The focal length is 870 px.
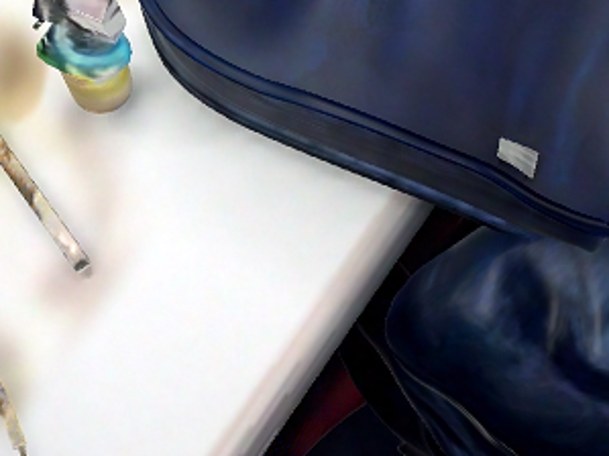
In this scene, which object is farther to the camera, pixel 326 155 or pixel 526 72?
pixel 326 155

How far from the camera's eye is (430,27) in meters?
0.580

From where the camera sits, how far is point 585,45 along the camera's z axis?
23.29 inches

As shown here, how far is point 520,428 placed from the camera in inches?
24.54

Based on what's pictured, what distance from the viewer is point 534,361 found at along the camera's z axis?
61.3cm

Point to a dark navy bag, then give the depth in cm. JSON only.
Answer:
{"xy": [467, 84], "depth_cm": 56.9}

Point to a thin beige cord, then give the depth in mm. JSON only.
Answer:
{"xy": [7, 404], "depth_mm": 603}

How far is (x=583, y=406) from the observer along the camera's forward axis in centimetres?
61.1

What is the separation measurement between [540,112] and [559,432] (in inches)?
8.71

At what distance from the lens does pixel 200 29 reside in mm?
574

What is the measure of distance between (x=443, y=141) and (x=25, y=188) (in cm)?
30.0

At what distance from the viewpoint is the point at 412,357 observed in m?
0.653

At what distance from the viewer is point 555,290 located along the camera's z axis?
0.612 m

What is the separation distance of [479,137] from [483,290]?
0.116m

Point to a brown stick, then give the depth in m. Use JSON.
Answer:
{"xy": [47, 214], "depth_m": 0.620}

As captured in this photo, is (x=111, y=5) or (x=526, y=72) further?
(x=526, y=72)

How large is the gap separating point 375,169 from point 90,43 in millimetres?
217

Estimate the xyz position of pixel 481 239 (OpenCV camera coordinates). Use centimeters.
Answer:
(12.8, 0.7, 63.9)

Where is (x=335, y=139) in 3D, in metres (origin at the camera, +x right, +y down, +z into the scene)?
(0.021, -0.062, 0.602)

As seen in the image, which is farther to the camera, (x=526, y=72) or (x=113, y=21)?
(x=526, y=72)

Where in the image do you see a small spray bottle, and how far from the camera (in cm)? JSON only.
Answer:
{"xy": [84, 49], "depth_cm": 55.2}
